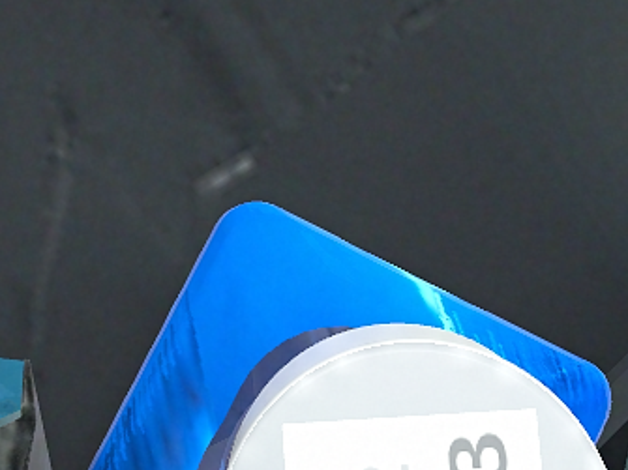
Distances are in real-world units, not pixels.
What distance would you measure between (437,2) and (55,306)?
0.154 meters

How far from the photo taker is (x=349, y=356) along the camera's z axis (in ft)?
0.320

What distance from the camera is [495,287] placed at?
0.316 metres

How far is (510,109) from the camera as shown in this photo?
1.072 feet

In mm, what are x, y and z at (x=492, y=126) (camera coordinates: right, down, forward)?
(57, -35, 324)

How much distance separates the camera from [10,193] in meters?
0.293

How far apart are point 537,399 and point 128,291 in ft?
0.695

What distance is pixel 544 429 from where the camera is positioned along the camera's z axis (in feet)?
0.317

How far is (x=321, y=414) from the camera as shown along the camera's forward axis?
0.317 feet

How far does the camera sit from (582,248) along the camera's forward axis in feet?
1.061

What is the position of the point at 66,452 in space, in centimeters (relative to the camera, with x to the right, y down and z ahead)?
(-7.0, 6.1, 28.4)

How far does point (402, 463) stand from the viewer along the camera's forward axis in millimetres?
96

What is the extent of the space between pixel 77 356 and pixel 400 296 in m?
0.154

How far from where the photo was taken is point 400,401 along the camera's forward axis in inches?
3.81

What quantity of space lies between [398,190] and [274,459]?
0.223 meters

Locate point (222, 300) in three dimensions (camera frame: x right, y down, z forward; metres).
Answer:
(-0.014, 0.010, 0.155)
